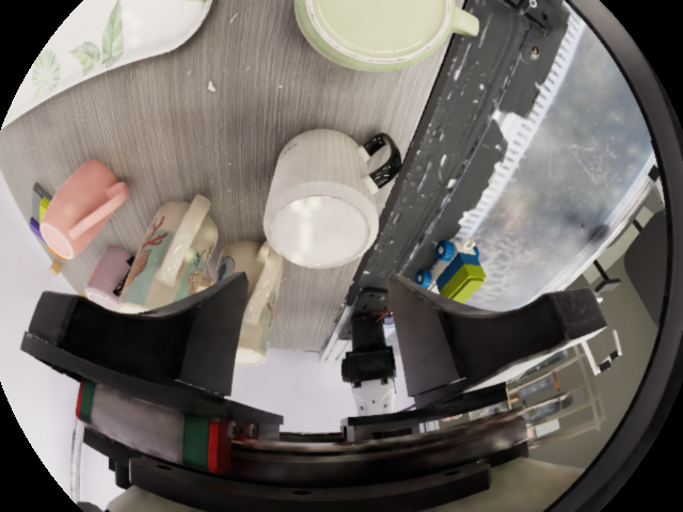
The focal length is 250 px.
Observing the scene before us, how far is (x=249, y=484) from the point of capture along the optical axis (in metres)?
0.022

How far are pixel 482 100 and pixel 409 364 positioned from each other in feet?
0.769

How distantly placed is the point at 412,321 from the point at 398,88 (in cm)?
19.0

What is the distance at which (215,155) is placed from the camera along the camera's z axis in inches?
8.51

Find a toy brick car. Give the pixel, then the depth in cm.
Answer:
(447, 250), 30.3 cm

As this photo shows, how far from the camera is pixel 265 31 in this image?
13.5 cm

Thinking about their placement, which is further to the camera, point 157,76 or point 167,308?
point 157,76

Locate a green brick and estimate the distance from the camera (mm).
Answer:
[461, 287], 288 mm

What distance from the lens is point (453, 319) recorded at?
7.9cm

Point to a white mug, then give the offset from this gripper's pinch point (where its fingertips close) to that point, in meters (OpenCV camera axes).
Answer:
(321, 166), offset (0.001, -0.069, 0.019)

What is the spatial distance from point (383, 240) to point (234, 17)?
0.296 m

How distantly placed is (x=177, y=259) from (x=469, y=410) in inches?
9.63

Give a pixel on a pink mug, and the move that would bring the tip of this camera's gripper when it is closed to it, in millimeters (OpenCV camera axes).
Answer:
(82, 203), offset (-263, -66, 19)

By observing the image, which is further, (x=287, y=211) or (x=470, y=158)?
(x=470, y=158)

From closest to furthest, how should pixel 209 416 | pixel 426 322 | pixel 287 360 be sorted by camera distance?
pixel 209 416, pixel 426 322, pixel 287 360

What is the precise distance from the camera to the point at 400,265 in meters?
0.360

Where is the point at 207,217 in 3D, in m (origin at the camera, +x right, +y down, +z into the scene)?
(-0.160, -0.047, 0.269)

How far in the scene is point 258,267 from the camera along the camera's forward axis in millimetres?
294

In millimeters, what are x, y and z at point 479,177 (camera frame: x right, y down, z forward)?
(155, -88, 243)

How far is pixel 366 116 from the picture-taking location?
201mm

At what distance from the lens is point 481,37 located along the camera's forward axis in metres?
0.133
